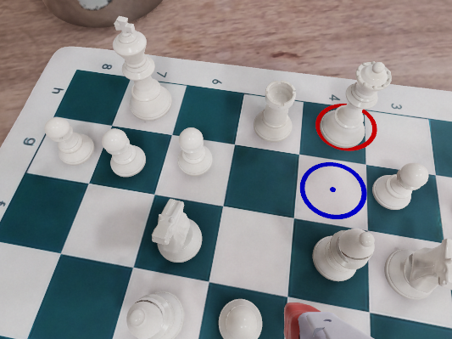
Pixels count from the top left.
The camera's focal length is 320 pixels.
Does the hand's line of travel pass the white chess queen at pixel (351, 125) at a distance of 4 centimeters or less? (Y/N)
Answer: N
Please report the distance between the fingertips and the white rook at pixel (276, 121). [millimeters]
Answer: 117 millimeters
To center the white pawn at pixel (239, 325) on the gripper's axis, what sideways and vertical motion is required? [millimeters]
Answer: 3 millimeters right, then 23 millimeters down
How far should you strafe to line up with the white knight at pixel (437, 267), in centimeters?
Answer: 8.2 centimeters right
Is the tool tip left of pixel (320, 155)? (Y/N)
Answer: Y
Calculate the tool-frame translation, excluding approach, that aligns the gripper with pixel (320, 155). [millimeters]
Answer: 53 millimeters right, then 38 millimeters up
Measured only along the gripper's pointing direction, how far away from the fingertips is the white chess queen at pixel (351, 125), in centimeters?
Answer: 9.8 centimeters
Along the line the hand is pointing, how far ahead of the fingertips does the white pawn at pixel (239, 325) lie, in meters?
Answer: 0.037 meters
